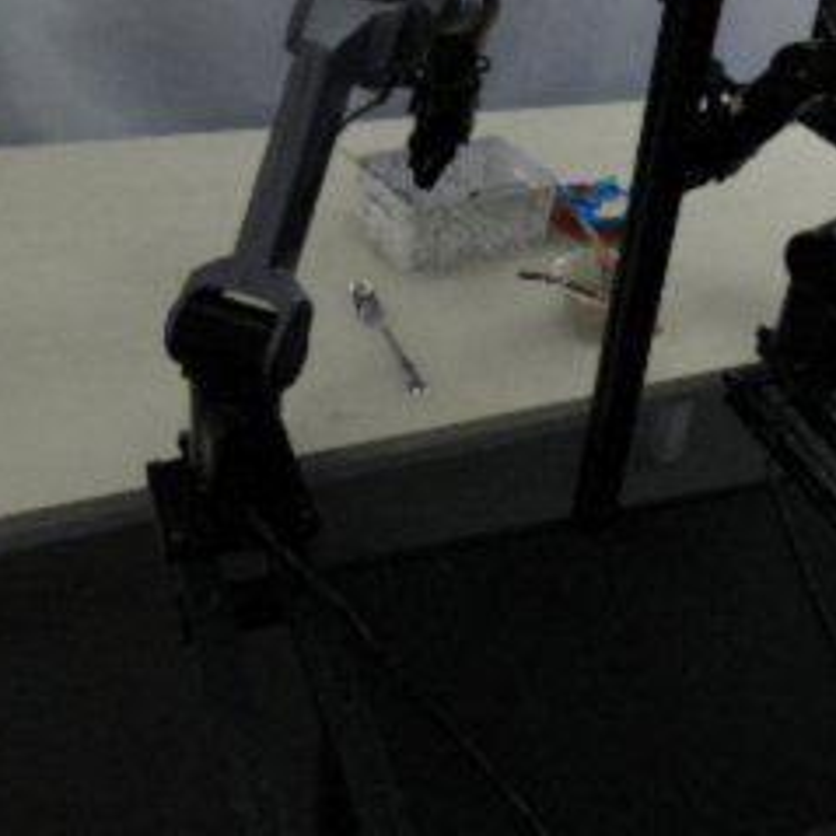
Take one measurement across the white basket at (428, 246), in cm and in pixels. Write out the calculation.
Real size ~ 23.9 cm
Edge pixels: (357, 218), (555, 188)
Apparent size = sqrt((555 - 357)**2 + (218 - 188)**2) = 200 px
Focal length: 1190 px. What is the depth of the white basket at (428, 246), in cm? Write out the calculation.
Depth = focal length * real size / apparent size = 1190 * 23.9 / 200 = 142.2 cm
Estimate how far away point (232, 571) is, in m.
1.966
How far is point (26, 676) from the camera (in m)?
1.737
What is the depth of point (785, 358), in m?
1.245
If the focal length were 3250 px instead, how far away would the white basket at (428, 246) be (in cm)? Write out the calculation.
Depth = focal length * real size / apparent size = 3250 * 23.9 / 200 = 388.4 cm
